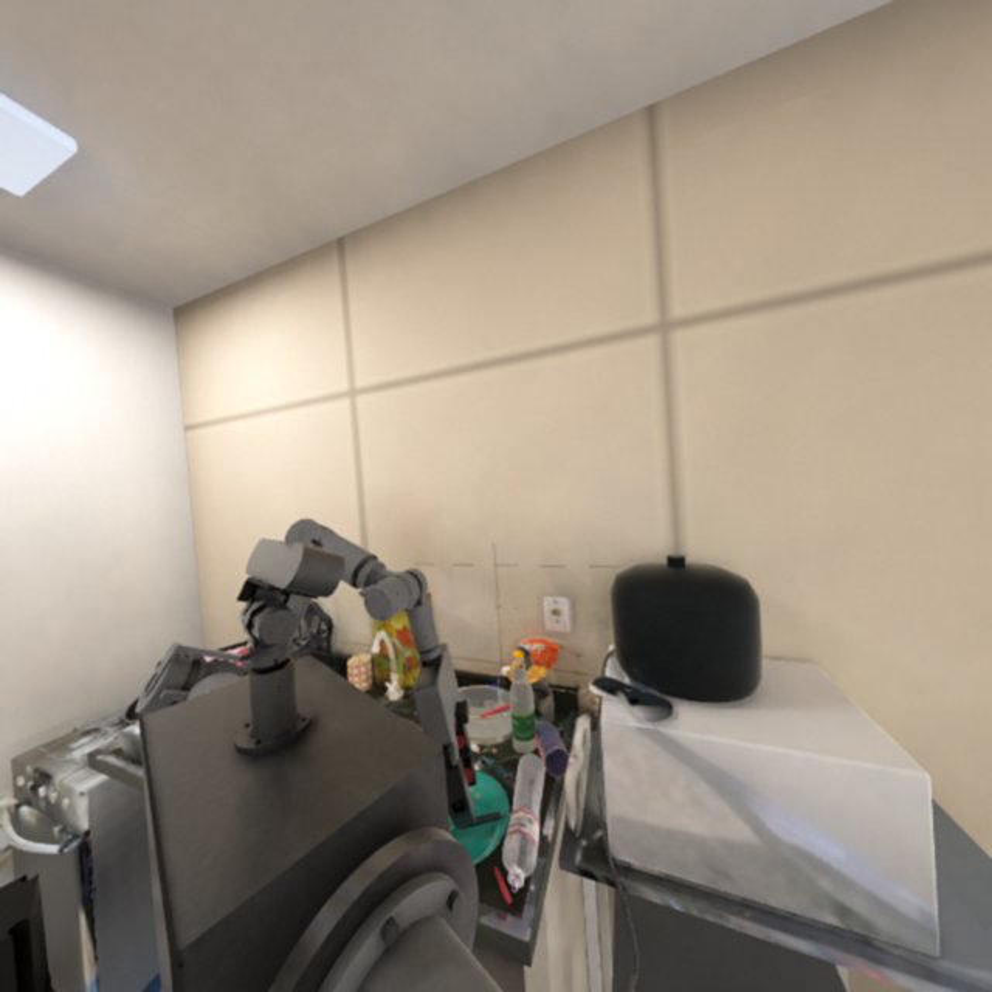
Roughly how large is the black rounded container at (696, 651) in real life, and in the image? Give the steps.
Real size: about 30.1 cm
Opposite edges: (682, 555), (691, 700)
Size in the image = sqrt((691 - 682)^2 + (700 - 555)^2) = 145 px
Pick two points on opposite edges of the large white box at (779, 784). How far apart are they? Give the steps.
Real size: about 46.5 cm
Opposite edges: (745, 897), (816, 666)
Size in the image = sqrt((816 - 745)^2 + (897 - 666)^2) = 242 px
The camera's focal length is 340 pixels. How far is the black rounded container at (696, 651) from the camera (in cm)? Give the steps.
Depth = focal length * real size / size in the image = 340 * 30.1 / 145 = 70.6 cm
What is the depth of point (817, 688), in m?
0.72
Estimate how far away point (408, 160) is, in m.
1.02
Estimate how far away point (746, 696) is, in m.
0.69
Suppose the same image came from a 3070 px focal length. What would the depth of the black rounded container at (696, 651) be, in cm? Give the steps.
Depth = focal length * real size / size in the image = 3070 * 30.1 / 145 = 637.3 cm
